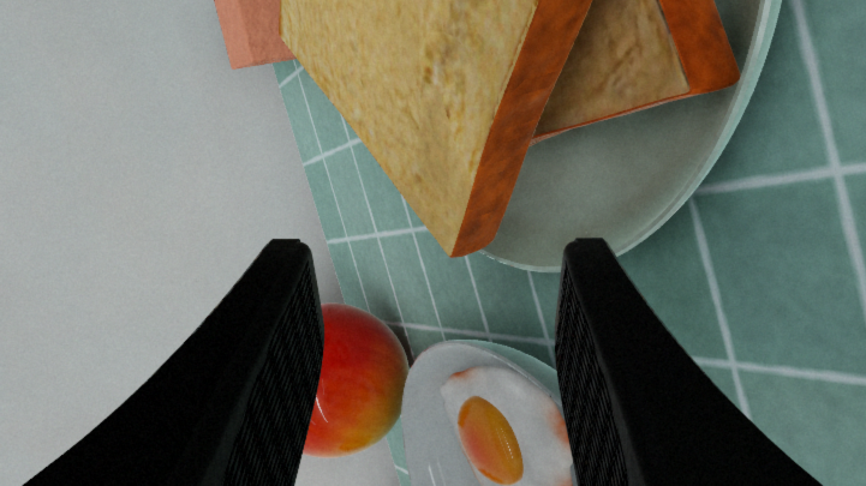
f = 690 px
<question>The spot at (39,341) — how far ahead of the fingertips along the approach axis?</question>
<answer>Approximately 0.15 m</answer>
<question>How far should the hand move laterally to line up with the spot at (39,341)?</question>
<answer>Left 0.20 m</answer>
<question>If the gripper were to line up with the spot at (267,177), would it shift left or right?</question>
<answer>Left</answer>
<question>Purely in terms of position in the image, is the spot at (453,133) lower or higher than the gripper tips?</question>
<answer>Higher</answer>
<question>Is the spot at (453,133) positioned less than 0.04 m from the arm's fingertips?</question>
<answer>Nope</answer>
